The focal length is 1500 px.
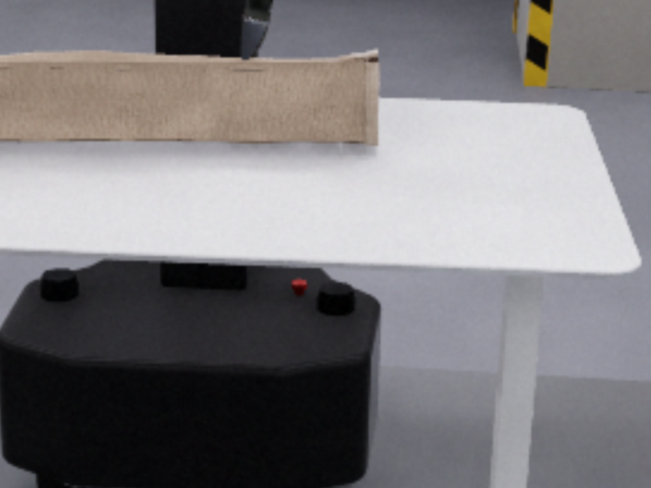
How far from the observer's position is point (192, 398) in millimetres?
2339

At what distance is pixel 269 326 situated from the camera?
245.9 cm

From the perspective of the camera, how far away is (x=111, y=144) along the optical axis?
1.796 m

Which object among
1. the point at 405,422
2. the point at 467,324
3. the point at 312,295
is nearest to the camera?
the point at 312,295

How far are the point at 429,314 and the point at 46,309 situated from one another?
101.8 centimetres

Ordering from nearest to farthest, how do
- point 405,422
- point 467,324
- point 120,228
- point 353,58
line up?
point 120,228 < point 353,58 < point 405,422 < point 467,324

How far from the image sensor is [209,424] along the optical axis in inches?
92.67

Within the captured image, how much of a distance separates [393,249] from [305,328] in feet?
3.180

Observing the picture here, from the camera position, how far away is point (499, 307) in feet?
10.822

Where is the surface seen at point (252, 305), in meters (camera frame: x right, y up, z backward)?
(-0.123, -0.103, -2.538)

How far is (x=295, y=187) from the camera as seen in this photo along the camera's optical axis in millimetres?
1667

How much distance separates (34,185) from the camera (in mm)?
1653

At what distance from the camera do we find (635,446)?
274.0 centimetres

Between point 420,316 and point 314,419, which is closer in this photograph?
point 314,419

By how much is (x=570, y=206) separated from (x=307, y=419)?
848 millimetres

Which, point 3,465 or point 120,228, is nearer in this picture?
point 120,228

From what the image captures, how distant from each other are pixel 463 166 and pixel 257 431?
29.96 inches

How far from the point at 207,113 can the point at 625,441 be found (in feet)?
4.338

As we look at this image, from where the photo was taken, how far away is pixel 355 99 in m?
1.751

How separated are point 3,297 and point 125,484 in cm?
98.5

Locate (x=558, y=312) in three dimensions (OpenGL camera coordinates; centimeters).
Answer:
(51.3, -15.0, -328.3)

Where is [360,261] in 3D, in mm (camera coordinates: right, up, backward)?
(34, -18, -1469)

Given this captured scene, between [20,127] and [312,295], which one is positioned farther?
[312,295]
